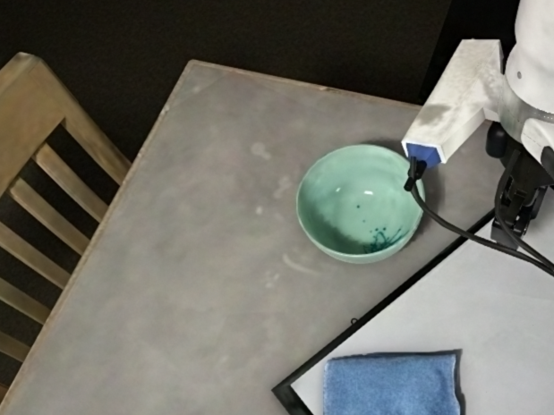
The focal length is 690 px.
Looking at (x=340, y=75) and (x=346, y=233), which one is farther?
(x=340, y=75)

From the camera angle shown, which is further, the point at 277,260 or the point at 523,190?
the point at 277,260

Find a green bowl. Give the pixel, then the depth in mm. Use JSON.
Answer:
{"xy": [336, 207], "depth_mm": 870}

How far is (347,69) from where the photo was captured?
76.64 inches

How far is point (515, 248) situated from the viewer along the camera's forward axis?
644mm

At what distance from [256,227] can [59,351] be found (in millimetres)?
290

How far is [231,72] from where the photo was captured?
3.351ft

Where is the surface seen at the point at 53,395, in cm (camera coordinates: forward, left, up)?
(83.0, 26.9, -22.7)

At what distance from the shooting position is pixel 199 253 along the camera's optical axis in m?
0.887

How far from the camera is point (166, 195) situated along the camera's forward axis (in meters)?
0.938

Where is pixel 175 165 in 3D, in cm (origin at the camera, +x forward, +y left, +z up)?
(96.0, 14.1, 5.9)

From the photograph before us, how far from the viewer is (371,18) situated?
2.021 metres

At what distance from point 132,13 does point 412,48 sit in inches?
35.65

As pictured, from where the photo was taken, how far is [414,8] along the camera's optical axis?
6.592 ft

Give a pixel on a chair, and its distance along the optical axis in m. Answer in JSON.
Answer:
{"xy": [24, 117], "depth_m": 0.935}

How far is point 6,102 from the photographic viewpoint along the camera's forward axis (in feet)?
2.985

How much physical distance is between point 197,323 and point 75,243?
0.311 m

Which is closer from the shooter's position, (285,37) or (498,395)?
(498,395)

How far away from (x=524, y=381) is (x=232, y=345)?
329 mm
